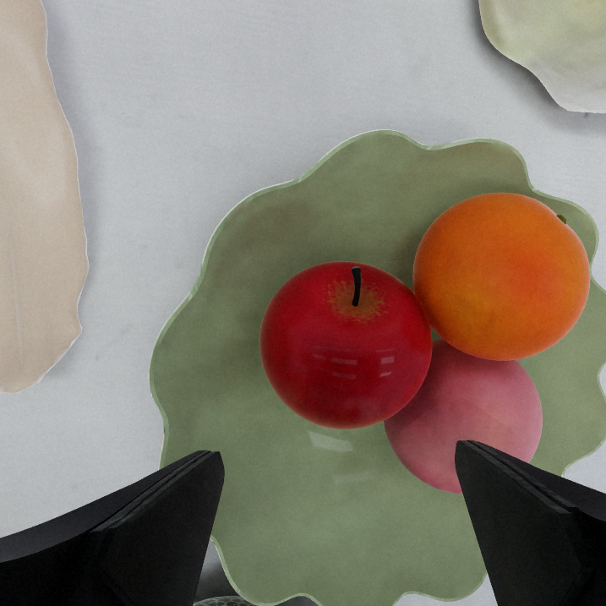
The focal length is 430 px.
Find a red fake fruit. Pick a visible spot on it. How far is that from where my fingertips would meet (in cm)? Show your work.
Where the fingertips would meet: at (338, 442), depth: about 13.8 cm
Red fake fruit: at (380, 345), depth: about 16.4 cm
Forward = object depth - fingertip depth = 16.4 - 13.8 = 2.6 cm
Right of the fingertips: about 1.6 cm
Down from the fingertips: about -3.0 cm
Distance = sqrt(forward^2 + right^2 + down^2) = sqrt(2.6^2 + 1.6^2 + (-3.0)^2) = 4.3 cm
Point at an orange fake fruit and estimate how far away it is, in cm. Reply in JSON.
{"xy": [490, 275], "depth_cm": 16.0}
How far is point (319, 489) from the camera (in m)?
0.238
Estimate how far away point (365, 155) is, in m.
0.171
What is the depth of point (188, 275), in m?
0.213
